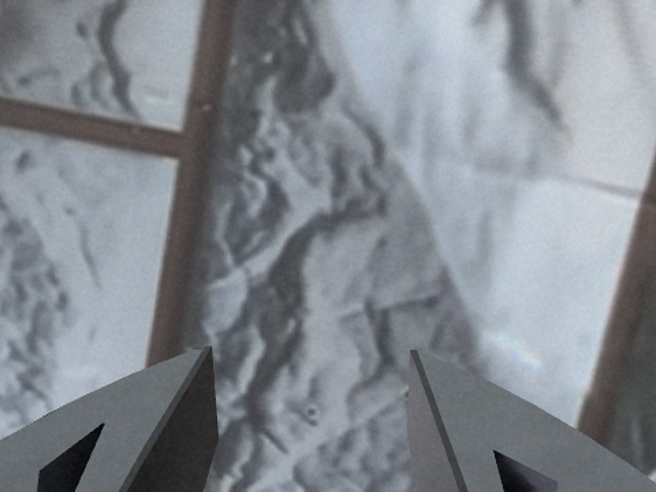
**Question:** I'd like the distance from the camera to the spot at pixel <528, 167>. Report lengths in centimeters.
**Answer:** 20.1 cm

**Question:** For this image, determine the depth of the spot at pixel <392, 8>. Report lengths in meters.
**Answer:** 0.195 m

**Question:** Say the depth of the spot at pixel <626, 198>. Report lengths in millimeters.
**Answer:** 201 mm

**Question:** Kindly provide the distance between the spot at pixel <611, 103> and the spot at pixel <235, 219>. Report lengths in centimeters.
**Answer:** 7.6 cm

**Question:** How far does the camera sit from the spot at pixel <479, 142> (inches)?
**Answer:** 7.9 in

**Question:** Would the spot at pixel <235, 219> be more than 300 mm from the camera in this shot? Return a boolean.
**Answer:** False

